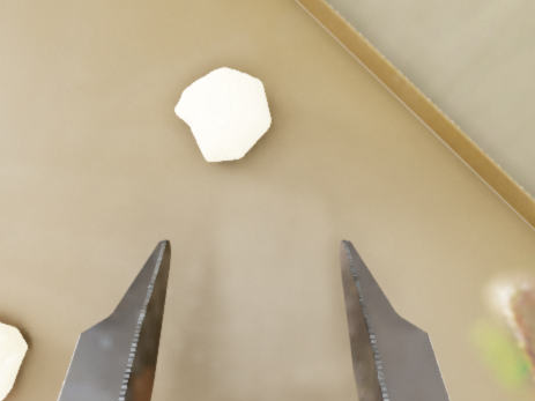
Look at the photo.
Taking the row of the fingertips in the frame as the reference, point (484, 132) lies above it.
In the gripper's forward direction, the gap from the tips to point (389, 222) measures 4.7 cm.
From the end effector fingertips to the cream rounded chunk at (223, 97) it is 7.3 cm.
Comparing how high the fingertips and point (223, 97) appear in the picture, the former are lower.
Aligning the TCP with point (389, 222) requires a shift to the right.
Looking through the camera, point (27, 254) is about 18.5 cm away.
